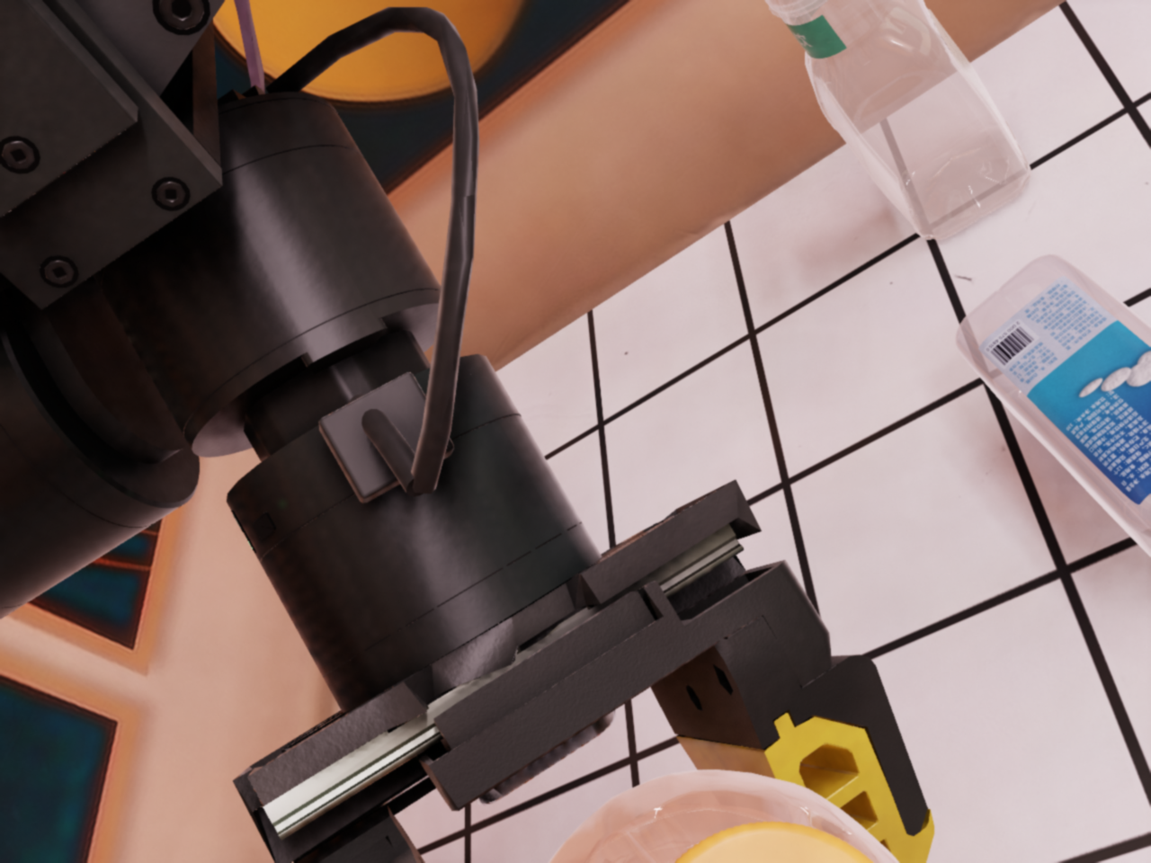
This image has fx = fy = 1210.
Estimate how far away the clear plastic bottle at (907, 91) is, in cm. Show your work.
True span: about 6.3 cm
Edges: (839, 134), (964, 56)
Apparent span = sqrt((964 - 839)^2 + (134 - 56)^2) = 147 px
Depth = focal length * true span / apparent span = 1210 * 6.3 / 147 = 51.9 cm
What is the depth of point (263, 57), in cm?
67.3
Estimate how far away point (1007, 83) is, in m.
0.593
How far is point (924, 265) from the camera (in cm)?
56.8
